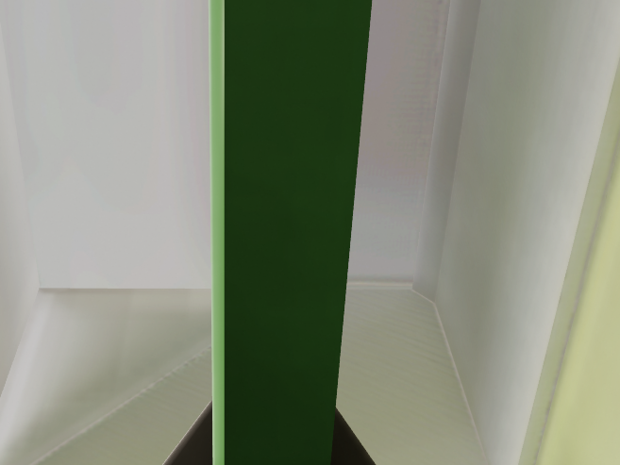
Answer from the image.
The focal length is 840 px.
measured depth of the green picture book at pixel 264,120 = 5.4 cm.
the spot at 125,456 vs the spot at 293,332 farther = The spot at 125,456.
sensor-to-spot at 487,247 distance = 44.3 cm.
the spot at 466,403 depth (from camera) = 47.8 cm.
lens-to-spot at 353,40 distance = 5.1 cm.
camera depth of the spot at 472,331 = 47.0 cm.
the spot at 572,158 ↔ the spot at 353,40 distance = 29.8 cm.
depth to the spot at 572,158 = 33.2 cm.
